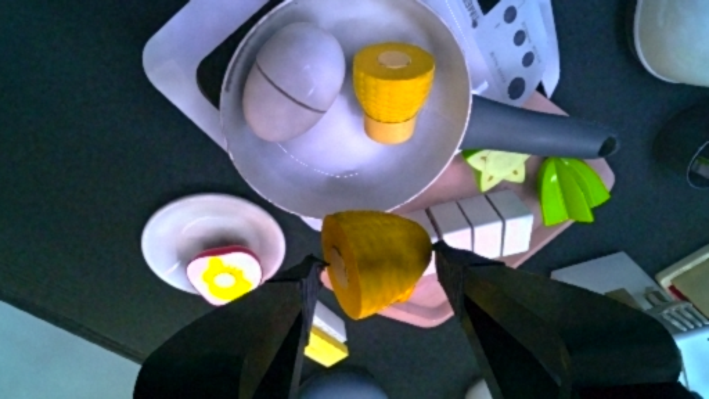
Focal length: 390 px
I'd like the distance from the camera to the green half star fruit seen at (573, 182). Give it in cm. Somewhere near 27.0 cm.
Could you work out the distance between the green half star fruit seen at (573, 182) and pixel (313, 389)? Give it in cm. They're about 31.1 cm apart.
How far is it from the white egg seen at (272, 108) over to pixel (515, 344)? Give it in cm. Somewhere around 12.6 cm.
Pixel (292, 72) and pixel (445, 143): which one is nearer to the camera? Going with pixel (292, 72).
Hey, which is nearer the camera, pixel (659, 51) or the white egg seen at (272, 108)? That's the white egg seen at (272, 108).
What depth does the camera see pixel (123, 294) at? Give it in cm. 31.5 cm from the camera.
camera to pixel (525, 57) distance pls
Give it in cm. Its depth is about 21.9 cm.
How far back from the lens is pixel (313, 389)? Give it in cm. 39.7 cm from the camera.
